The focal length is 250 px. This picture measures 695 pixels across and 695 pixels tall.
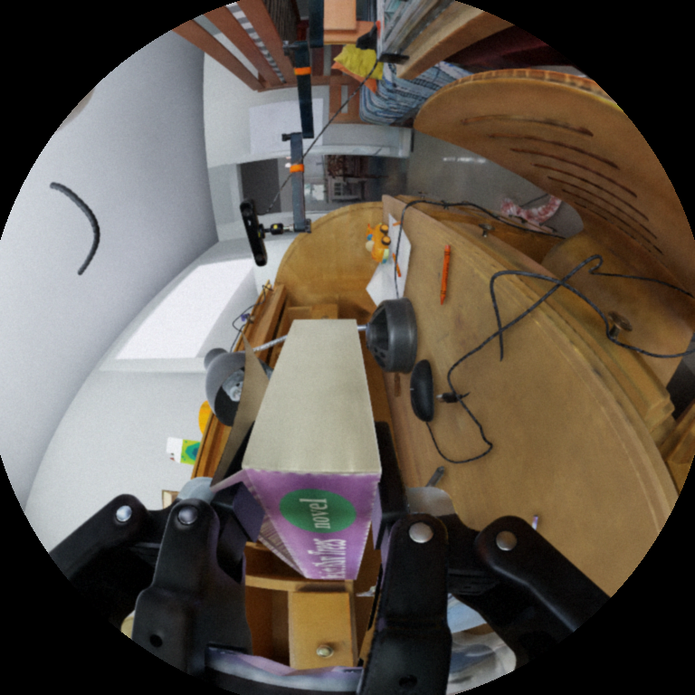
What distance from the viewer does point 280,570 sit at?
0.39 m

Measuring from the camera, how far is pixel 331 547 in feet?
0.27

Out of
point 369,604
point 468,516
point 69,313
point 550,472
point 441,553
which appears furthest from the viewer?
point 69,313

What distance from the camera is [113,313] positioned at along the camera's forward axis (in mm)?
1171

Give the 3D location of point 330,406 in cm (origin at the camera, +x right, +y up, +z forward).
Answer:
(-0.5, -1.8, 7.3)

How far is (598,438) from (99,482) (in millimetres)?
1284

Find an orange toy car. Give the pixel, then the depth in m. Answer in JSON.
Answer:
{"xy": [378, 235], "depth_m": 0.650}

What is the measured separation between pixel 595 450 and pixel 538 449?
2.30 inches

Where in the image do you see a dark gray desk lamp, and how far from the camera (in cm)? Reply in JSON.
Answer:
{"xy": [398, 342], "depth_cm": 47.7}

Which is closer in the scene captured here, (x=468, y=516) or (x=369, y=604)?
(x=468, y=516)

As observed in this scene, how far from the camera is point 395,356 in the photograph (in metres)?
0.49

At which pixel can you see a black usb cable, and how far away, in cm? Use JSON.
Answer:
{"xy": [447, 399], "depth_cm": 30.5}

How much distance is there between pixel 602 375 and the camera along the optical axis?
9.9cm

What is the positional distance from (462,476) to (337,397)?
0.29m

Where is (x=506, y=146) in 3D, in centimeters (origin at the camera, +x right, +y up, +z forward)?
(20.1, 25.5, 19.8)

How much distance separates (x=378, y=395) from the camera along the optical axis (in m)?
0.81

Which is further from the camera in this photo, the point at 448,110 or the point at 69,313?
the point at 69,313

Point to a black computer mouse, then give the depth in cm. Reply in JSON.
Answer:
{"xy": [421, 379], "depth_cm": 39.6}

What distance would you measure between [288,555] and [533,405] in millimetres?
201

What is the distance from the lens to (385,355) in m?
0.50

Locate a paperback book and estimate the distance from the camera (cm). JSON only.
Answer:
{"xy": [323, 424], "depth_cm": 6.6}

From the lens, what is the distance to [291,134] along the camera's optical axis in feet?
1.31
